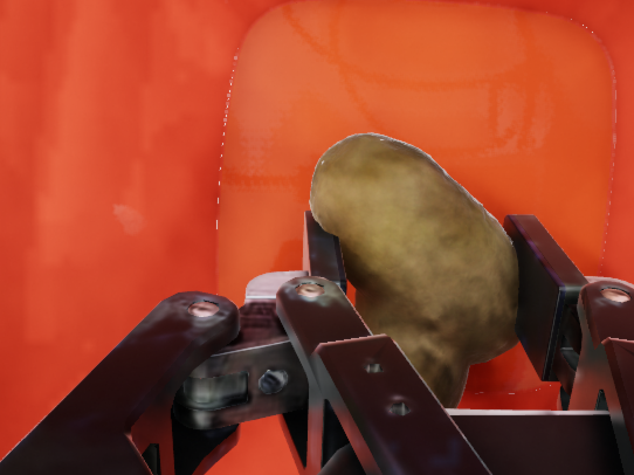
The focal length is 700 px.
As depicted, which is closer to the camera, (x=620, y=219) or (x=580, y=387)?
(x=580, y=387)

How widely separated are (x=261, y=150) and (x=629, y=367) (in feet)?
0.40

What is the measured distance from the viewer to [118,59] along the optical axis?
16.8 centimetres

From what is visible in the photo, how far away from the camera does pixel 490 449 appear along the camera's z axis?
9.2 cm

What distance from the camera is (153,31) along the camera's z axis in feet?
0.57

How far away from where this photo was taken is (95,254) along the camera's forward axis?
169mm

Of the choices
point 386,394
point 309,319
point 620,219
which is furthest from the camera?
point 620,219

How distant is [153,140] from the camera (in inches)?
7.06

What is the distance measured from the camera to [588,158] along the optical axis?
188 mm

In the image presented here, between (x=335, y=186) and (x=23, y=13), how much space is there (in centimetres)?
7.4

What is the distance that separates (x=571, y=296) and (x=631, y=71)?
7.9 cm

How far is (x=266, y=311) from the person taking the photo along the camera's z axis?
0.13 meters

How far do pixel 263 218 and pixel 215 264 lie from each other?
1.9cm

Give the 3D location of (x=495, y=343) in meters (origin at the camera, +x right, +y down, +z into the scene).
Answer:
(0.040, 0.024, 0.158)

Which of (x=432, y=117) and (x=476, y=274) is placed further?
(x=432, y=117)

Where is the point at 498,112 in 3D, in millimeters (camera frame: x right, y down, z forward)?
(49, -33, 189)

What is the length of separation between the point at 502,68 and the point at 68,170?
0.11 metres

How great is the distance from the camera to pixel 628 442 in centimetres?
8.6

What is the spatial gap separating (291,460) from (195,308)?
77mm

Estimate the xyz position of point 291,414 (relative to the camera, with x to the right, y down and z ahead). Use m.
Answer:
(-0.005, 0.032, 0.127)

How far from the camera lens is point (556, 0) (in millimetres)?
182

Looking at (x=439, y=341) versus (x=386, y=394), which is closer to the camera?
(x=386, y=394)

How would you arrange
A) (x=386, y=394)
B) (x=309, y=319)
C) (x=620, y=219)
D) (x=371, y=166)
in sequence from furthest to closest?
(x=620, y=219), (x=371, y=166), (x=309, y=319), (x=386, y=394)
